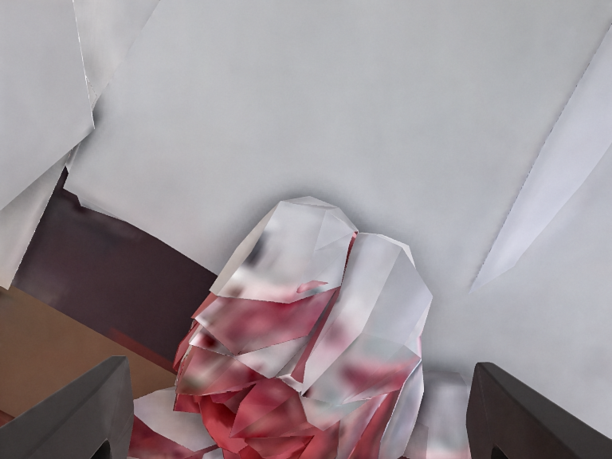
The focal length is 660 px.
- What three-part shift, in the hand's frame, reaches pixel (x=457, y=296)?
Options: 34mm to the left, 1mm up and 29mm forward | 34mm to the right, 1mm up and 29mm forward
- 34mm to the right, 1mm up and 29mm forward
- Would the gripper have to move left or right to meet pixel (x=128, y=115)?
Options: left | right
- left
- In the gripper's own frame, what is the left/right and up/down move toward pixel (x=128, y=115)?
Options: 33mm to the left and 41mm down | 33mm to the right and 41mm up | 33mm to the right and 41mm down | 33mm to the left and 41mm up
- 33mm to the left and 41mm up
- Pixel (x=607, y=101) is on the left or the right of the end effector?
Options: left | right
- right
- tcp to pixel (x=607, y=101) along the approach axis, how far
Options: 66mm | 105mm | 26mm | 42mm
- 26mm
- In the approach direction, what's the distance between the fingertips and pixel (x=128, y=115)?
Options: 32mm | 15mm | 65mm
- 32mm
